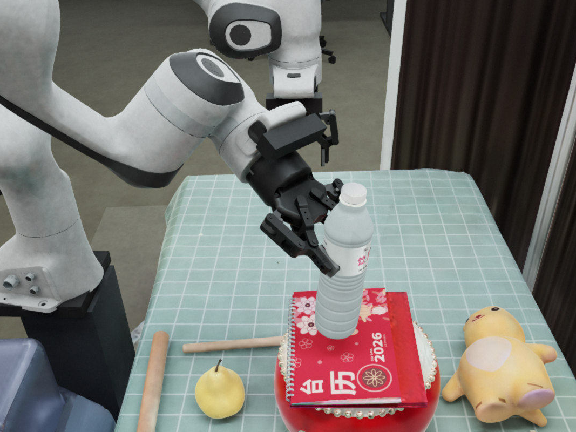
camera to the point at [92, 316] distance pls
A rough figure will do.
116 centimeters
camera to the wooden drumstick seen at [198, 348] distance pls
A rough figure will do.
105 centimeters
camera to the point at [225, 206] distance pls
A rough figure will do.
144 centimeters
